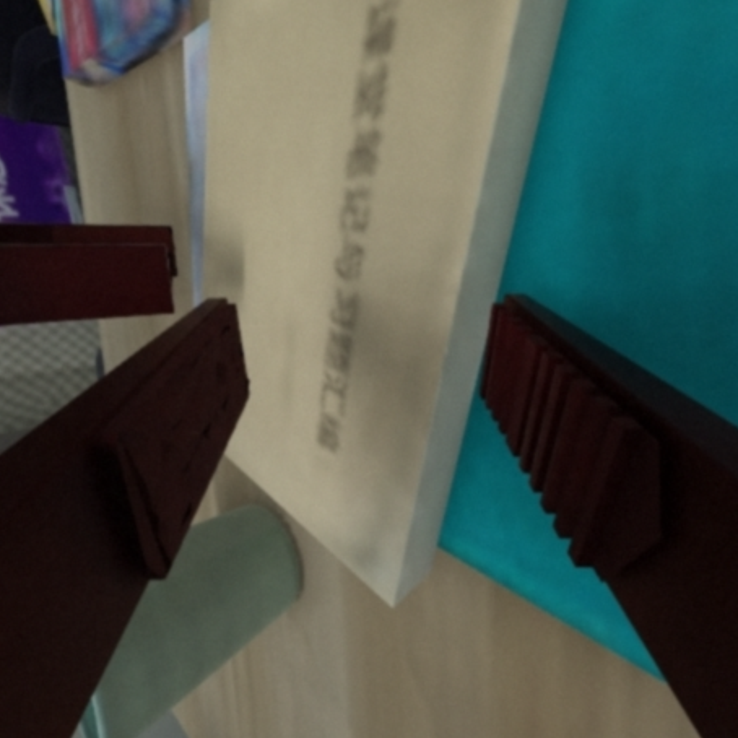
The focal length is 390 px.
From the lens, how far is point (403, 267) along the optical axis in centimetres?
10.4

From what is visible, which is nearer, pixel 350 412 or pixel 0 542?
pixel 0 542

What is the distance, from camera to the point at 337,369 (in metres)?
0.126

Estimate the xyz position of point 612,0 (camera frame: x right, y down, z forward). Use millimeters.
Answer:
(51, -80, 87)

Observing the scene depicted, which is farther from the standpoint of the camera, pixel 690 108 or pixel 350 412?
pixel 350 412

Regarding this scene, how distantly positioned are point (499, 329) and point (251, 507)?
0.212 m

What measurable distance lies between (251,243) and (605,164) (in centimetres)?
11.3

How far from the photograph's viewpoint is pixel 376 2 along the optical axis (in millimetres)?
97

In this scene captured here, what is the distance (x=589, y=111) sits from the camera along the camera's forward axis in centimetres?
9.3

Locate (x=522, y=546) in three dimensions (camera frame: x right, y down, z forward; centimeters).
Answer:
(4.4, 5.2, 11.9)

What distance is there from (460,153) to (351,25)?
2.04 inches

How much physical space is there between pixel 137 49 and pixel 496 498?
1.111ft

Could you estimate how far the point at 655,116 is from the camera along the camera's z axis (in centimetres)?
8.6

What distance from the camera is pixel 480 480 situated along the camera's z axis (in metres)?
0.125

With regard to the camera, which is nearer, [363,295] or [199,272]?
[363,295]

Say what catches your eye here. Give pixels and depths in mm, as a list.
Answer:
- cream book [343,64]: 107 mm

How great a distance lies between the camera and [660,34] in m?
0.083

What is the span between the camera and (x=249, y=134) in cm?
13.8
